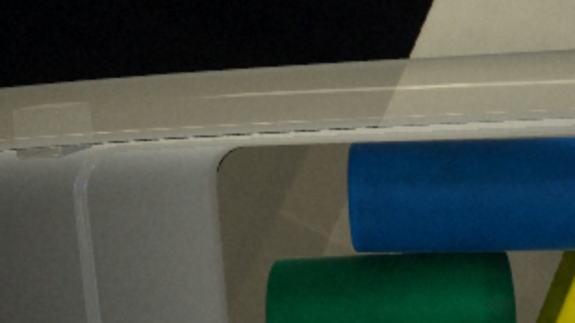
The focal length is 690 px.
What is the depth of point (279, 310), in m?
0.171
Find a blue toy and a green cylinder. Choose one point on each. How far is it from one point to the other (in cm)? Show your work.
Blue toy: pixel (414, 195), depth ≈ 16.4 cm
Green cylinder: pixel (308, 299), depth ≈ 17.1 cm
Offset in the image plane ≈ 3.7 cm
Depth offset = 17.1 - 16.4 = 0.7 cm
Distance = √(offset in the image plane² + depth offset²) = √(3.7² + 0.7²) = 3.8 cm
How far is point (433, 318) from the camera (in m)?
0.167
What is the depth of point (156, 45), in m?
0.959
